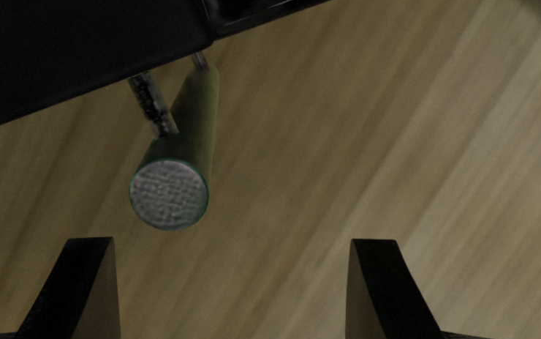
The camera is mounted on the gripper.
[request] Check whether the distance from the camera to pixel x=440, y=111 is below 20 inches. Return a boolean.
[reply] true
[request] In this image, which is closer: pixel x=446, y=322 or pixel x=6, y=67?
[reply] It's pixel x=6, y=67.
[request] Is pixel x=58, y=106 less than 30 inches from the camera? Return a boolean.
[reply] true
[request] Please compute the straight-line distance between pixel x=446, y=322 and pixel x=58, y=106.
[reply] Somewhere around 9.8 inches.
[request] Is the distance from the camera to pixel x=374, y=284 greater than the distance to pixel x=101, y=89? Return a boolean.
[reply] false
